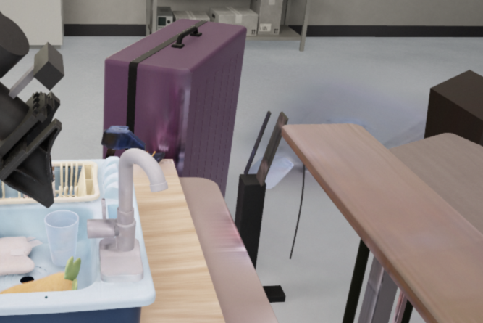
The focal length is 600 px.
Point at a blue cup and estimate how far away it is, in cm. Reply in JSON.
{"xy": [58, 225], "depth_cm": 86.1}
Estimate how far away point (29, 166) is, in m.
0.739
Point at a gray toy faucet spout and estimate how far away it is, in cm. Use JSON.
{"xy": [124, 207], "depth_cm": 75.0}
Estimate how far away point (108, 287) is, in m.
0.727
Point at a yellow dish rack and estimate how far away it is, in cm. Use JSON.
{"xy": [91, 189], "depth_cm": 97.6}
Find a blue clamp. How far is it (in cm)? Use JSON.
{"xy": [116, 136], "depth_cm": 119.7}
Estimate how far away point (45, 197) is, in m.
0.765
